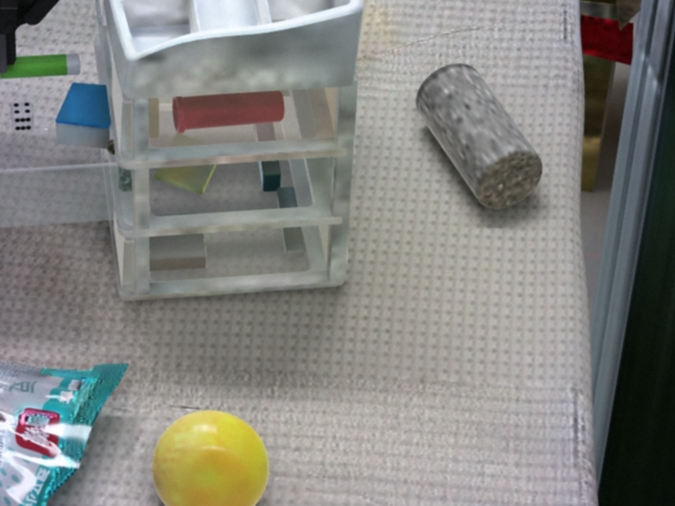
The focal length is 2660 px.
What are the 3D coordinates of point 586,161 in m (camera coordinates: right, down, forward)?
(0.284, -0.104, 3.028)

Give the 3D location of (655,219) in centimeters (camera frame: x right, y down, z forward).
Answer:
(27.7, -2.9, 231.1)

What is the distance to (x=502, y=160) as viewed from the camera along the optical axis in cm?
190.2

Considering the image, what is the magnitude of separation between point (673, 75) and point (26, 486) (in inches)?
30.46

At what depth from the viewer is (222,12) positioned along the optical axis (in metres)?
1.782

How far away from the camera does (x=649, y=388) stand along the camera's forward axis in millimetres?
2407

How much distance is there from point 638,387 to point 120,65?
85.4cm

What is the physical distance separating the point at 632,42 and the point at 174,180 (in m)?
1.087

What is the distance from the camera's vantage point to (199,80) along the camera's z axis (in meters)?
1.721

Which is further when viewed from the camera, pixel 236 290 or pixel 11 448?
pixel 236 290

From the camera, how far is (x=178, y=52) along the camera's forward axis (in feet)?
5.586

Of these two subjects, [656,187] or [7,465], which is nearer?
[7,465]

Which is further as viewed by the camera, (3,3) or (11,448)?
(3,3)

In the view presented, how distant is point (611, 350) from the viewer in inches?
96.30

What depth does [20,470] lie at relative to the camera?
168.7 cm

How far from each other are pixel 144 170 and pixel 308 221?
0.410ft

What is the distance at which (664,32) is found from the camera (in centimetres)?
219.1
